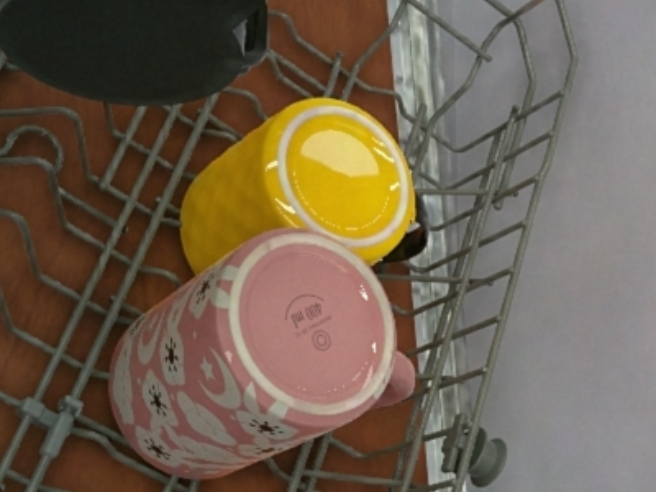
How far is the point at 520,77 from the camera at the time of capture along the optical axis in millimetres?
758

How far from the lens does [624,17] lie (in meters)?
0.687

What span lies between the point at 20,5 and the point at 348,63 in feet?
1.527

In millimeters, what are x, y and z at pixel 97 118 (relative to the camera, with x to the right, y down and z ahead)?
(-114, -63, 635)

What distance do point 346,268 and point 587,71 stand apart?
9.83 inches

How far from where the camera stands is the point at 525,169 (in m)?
0.742

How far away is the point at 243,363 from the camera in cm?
48.8

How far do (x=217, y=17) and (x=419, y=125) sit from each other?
46.0 centimetres

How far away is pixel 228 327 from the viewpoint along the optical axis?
49.1 cm

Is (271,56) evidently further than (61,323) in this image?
Yes

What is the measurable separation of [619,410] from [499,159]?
5.93 inches

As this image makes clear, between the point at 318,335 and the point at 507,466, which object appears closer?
the point at 318,335

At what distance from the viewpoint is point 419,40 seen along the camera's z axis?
790mm

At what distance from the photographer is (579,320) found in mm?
684

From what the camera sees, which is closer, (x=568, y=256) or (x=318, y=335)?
(x=318, y=335)

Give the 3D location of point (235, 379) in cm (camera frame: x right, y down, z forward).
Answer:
(-3.6, 5.1, 49.0)

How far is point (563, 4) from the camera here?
2.309 ft
